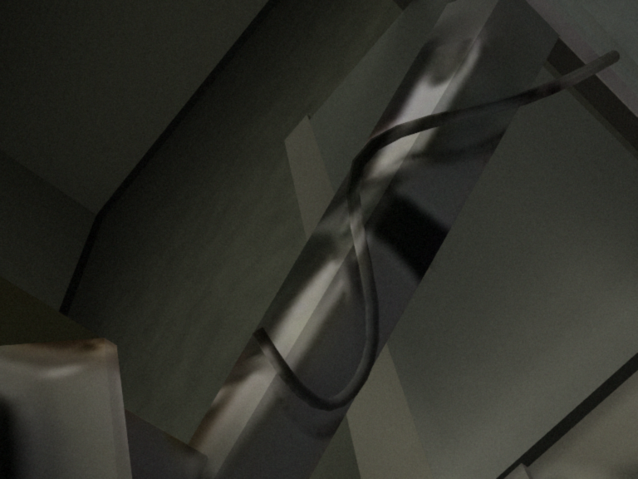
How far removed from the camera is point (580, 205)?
2.240 feet

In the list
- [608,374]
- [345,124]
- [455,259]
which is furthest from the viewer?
[345,124]

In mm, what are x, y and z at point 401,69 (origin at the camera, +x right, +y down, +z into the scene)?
(140, -287, 1292)

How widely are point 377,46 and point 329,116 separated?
167mm

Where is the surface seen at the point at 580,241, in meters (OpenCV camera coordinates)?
(0.223, 0.002, 0.653)

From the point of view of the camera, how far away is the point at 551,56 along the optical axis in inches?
18.02

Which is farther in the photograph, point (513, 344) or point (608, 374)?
point (513, 344)

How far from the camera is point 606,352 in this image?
0.56 metres

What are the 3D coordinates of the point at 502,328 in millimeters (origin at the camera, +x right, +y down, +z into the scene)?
(160, 77, 668)

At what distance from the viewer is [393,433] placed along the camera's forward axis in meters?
0.70

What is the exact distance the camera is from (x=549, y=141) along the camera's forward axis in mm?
787

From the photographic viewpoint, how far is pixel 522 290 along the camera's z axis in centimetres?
67.7

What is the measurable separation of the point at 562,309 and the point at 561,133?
23.3cm

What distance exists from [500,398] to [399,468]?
4.54 inches

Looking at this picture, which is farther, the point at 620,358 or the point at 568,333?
the point at 568,333

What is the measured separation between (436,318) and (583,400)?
0.747 ft

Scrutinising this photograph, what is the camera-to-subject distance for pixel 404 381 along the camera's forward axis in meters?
0.74

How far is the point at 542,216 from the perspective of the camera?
2.356 ft

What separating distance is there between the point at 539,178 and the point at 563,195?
0.174 ft

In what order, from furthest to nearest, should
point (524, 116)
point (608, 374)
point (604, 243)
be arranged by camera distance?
point (524, 116) → point (604, 243) → point (608, 374)

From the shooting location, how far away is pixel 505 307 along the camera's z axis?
681mm

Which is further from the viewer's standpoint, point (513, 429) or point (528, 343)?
point (528, 343)

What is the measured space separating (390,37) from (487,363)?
3.093 ft
